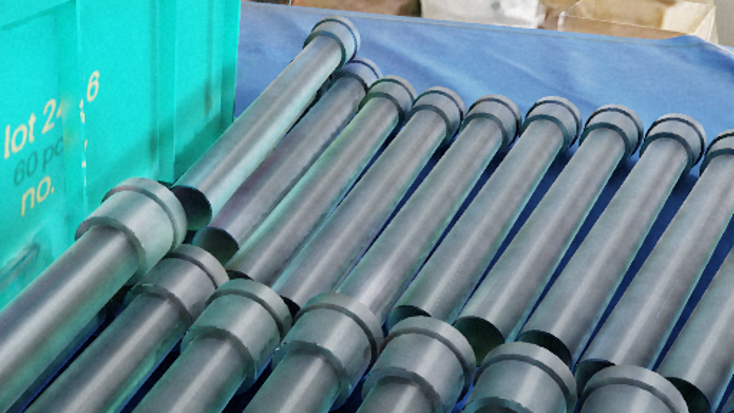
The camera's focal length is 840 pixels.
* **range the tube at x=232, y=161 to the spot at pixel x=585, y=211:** 7.0 inches
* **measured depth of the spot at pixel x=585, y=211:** 16.5 inches
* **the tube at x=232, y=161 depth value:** 15.8 inches
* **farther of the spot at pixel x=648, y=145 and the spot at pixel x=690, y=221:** the spot at pixel x=648, y=145
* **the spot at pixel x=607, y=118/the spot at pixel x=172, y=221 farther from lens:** the spot at pixel x=607, y=118
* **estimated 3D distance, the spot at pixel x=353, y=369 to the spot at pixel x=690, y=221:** 7.5 inches
